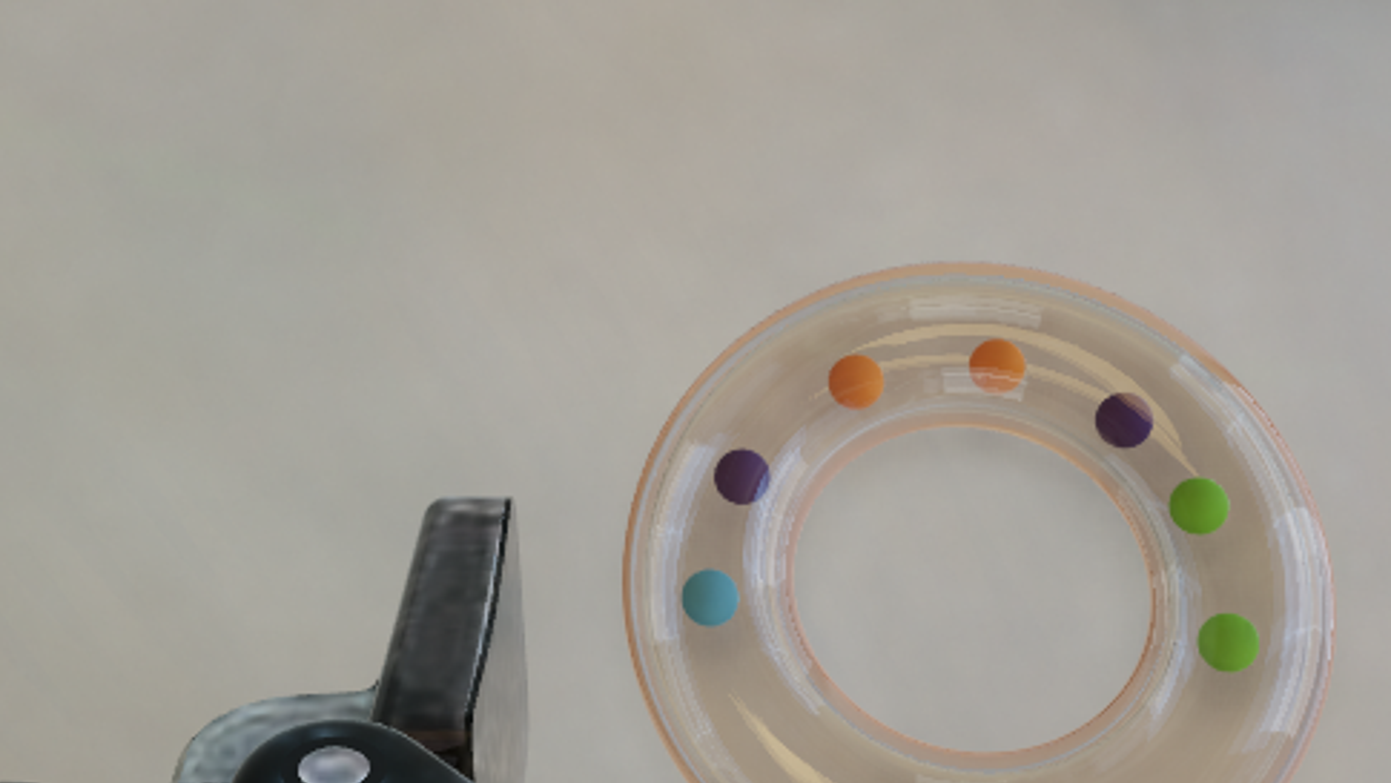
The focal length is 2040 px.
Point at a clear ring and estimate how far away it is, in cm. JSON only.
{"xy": [847, 391], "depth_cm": 24.7}
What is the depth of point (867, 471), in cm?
26.4
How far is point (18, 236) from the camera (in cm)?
28.8
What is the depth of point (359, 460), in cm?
27.0
